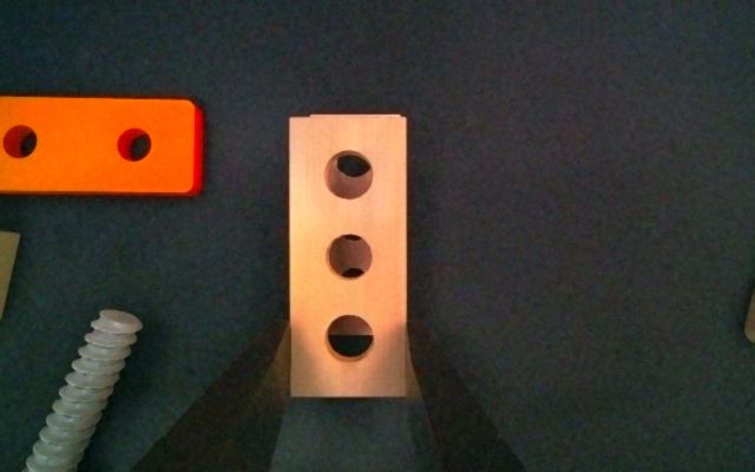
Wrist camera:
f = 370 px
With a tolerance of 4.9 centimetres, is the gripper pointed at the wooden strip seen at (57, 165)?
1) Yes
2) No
2)

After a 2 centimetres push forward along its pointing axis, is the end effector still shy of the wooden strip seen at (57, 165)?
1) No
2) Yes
2)

